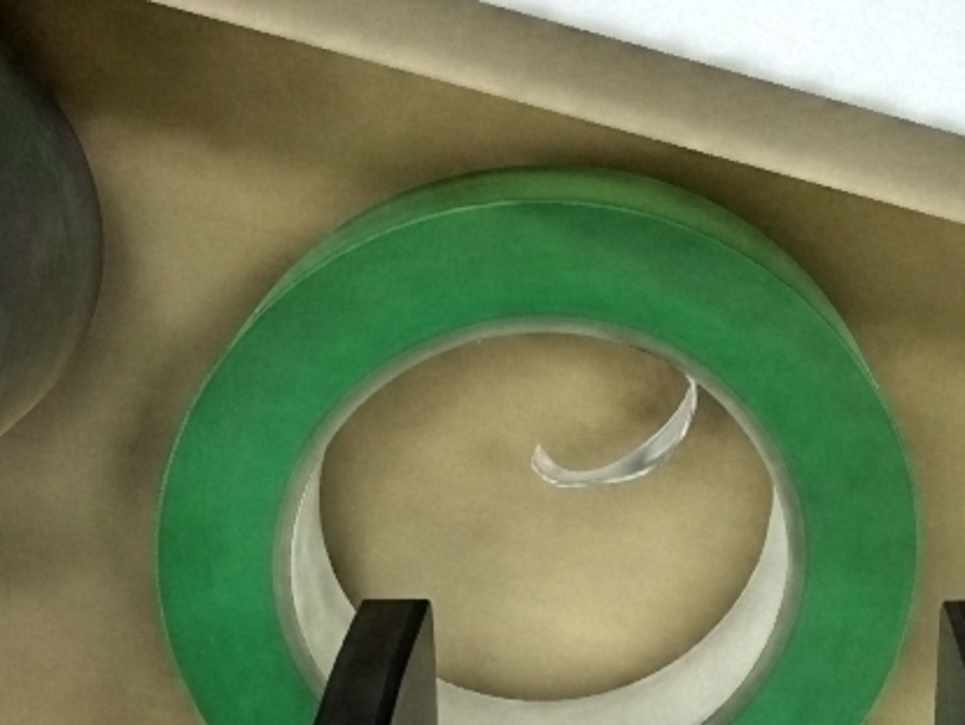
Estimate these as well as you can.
how far in front of the tool tip is the large green tape at column 224, row 548, along the approach
(Unit: cm)

around 6.3 centimetres

how far in front of the tool tip is point column 136, row 241, along the approach
(Unit: cm)

around 9.0 centimetres

Where does point column 136, row 241 lie vertically with respect to the gripper's line of approach, according to the wrist camera? (Unit: cm)

up by 2.2 centimetres

So if I just push forward from here, do I pass within 3.3 centimetres of the large green tape at column 224, row 548? True or false?

false

